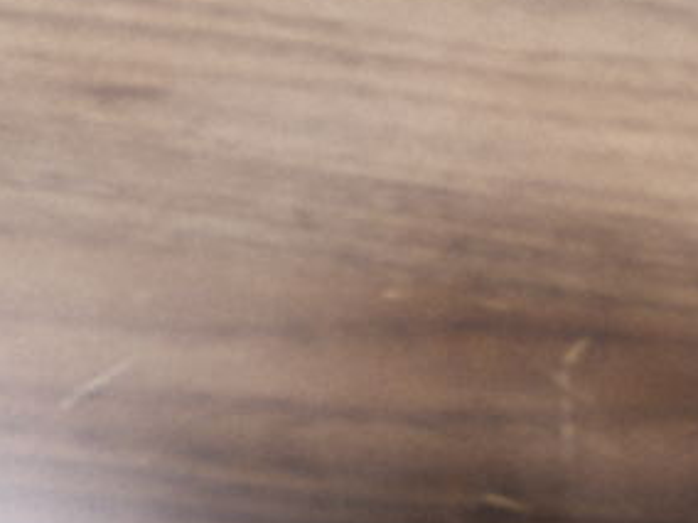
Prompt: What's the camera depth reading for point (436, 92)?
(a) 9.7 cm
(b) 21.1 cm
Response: (b)

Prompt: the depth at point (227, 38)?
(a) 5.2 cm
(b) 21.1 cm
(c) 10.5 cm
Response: (b)

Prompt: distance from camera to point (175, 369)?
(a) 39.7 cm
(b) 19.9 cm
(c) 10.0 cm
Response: (b)

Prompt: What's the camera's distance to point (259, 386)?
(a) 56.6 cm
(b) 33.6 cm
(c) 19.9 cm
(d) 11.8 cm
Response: (c)

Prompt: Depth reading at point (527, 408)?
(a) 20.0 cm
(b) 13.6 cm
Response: (a)

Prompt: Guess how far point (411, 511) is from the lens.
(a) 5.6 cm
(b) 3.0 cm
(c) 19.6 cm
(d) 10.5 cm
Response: (c)

